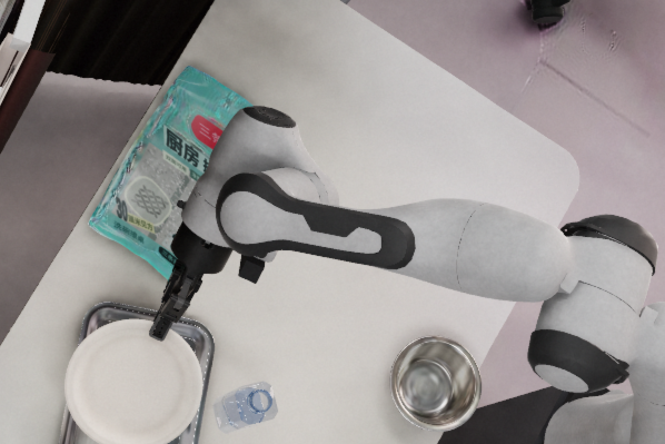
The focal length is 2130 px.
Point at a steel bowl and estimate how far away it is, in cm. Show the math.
Position in the image: (420, 376)
Opposite edges: (435, 335), (435, 431)
Apparent size = 431 - 335 = 96 px
Physical size ≈ 13.6 cm
Distance from the camera = focal length * physical size / apparent size = 2130 * 13.6 / 96 = 301.8 cm
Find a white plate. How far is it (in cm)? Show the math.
Position in the image: (158, 387)
Opposite edges: (64, 385), (202, 385)
Apparent size = 202 - 64 = 138 px
Physical size ≈ 18.1 cm
Distance from the camera = focal length * physical size / apparent size = 2130 * 18.1 / 138 = 279.4 cm
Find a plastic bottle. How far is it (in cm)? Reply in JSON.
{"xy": [229, 407], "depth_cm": 286.3}
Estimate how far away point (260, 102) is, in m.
3.04
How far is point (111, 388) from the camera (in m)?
2.82
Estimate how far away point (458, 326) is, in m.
3.07
